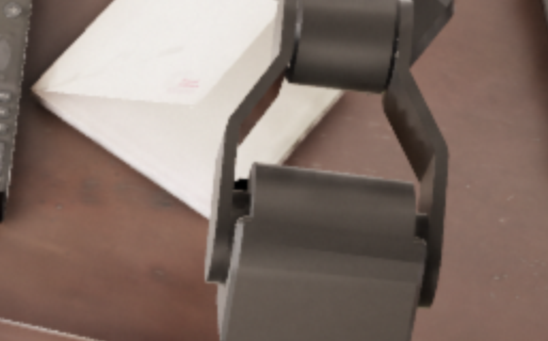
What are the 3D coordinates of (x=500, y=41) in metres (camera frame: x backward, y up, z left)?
(-1.745, 0.069, -0.120)

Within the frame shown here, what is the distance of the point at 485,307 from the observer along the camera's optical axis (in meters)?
1.657

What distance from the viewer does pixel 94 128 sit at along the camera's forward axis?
167.4 centimetres

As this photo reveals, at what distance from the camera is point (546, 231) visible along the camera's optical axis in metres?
1.686

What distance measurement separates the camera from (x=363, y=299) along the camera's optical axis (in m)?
1.181

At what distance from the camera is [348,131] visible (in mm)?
1702

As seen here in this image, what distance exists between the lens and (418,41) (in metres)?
1.560

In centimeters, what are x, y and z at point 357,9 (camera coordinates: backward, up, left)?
(-121.7, 6.0, -3.1)

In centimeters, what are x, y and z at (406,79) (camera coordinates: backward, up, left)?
(-121.2, 3.3, -4.9)

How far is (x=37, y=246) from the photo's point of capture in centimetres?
164.0

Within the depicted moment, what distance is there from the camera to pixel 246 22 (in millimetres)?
1636

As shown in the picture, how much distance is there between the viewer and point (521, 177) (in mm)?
1701
